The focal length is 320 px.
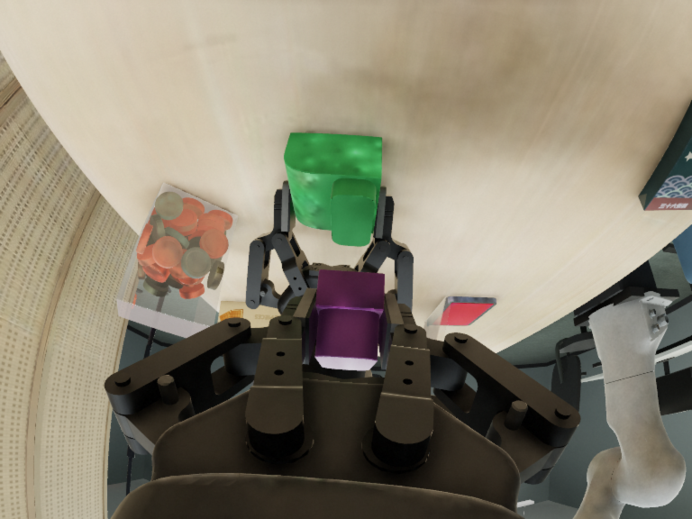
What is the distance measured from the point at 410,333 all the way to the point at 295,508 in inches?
3.66

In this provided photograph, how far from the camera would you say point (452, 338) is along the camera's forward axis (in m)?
0.11

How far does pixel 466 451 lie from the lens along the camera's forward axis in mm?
57

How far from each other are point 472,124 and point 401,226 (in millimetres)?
130

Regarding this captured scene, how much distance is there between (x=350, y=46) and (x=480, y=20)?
71mm

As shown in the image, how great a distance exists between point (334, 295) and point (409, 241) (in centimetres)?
19.4

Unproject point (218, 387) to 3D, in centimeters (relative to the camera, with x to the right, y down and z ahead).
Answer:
(-4.6, 4.6, 10.0)

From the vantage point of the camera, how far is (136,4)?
0.349ft

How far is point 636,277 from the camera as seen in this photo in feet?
1.37

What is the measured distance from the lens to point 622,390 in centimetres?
36.9

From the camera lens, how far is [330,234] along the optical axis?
316mm

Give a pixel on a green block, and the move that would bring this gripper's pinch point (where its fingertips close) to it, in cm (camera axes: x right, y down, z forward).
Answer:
[333, 184], offset (-0.9, -7.2, 3.3)

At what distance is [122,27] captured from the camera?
0.385 feet

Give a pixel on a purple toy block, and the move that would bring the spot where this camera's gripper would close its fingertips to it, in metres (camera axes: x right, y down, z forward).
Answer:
[339,296], offset (-0.005, -0.010, -0.014)

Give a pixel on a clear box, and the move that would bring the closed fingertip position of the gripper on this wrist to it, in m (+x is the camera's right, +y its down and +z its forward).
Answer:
[175,286], offset (-0.139, -0.005, 0.075)

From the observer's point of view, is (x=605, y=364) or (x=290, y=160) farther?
(x=605, y=364)

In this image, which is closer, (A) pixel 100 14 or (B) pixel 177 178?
(A) pixel 100 14

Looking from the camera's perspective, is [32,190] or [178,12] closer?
[178,12]

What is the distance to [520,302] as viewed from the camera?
456 millimetres

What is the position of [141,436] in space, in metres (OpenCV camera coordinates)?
(-0.053, 0.046, 0.061)
